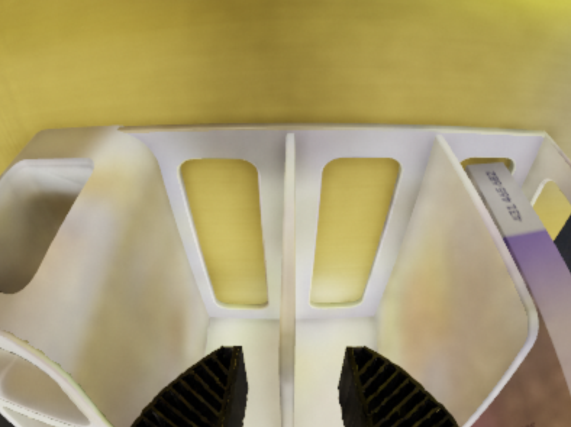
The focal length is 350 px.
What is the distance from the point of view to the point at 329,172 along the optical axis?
0.691 ft

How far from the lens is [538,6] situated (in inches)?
4.97

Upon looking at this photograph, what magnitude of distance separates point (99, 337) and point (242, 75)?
14.1cm

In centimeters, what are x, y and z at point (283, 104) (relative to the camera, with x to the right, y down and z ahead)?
(-0.1, -5.7, 17.7)

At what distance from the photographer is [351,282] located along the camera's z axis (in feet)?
0.986

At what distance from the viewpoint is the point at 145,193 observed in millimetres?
181

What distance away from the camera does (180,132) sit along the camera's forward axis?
0.597ft

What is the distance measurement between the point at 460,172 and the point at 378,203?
7.7 cm

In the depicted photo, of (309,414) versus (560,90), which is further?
(309,414)

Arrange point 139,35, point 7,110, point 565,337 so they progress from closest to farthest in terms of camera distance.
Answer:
point 565,337, point 139,35, point 7,110

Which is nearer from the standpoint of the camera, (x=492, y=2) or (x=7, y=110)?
(x=492, y=2)

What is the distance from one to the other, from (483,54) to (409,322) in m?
0.179

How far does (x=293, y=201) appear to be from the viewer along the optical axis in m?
0.145

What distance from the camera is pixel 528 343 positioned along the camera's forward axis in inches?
3.91

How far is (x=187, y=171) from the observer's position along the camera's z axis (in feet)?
0.690

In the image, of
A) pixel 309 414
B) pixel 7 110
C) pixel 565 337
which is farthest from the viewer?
pixel 309 414

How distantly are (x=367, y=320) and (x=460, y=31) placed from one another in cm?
27.5

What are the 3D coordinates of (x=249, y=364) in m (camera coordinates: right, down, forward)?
(-0.033, 0.142, 0.305)

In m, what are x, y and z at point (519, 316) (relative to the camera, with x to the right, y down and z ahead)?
(0.085, 0.041, 0.105)

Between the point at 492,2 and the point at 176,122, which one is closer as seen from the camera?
the point at 492,2

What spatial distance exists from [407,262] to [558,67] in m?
0.166

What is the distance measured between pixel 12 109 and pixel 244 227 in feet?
0.605

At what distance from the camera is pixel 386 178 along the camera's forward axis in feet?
0.701
